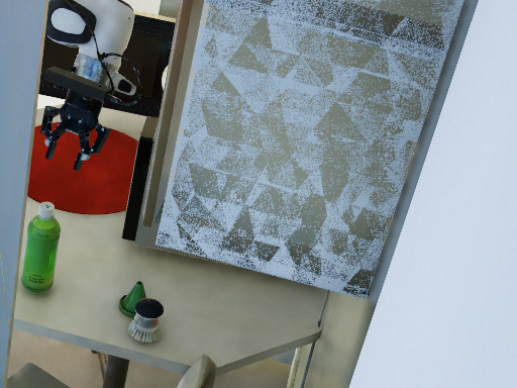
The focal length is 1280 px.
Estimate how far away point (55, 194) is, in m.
2.93
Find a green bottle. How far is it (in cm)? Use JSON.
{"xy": [41, 275], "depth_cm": 261.3}
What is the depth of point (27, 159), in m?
1.71
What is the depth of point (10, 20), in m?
1.59
